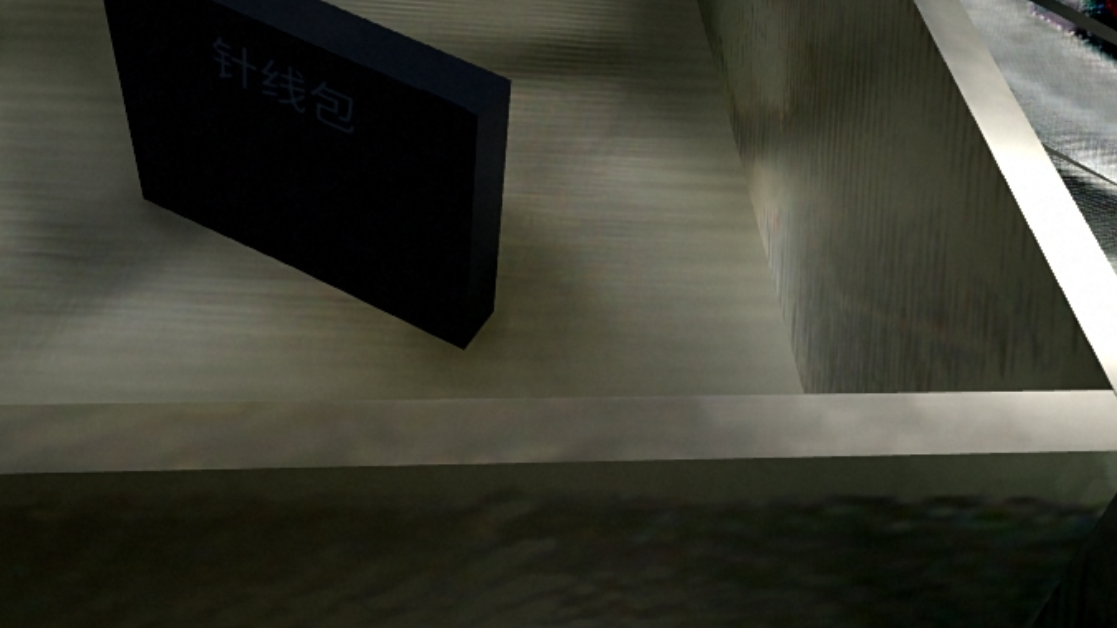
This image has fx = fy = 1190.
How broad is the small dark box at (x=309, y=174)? 7.5 cm
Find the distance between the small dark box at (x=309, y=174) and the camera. 20.4 cm
